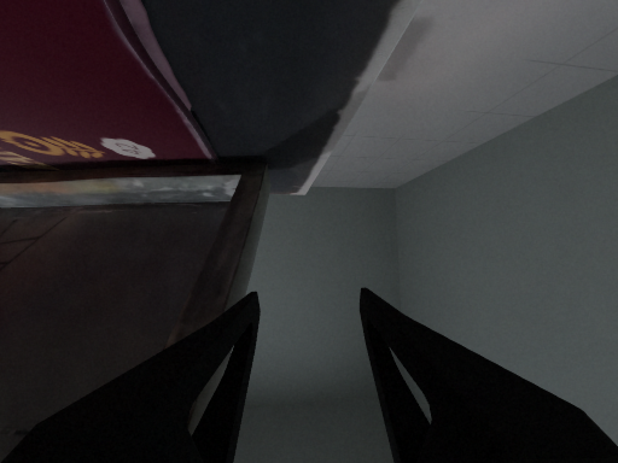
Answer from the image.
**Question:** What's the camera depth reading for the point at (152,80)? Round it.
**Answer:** I'd estimate 15 cm.

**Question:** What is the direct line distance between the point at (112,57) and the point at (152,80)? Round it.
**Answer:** ~2 cm

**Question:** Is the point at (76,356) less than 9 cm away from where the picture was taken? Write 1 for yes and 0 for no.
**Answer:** 0

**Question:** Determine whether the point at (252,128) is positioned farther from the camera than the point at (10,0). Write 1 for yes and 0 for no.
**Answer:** 1

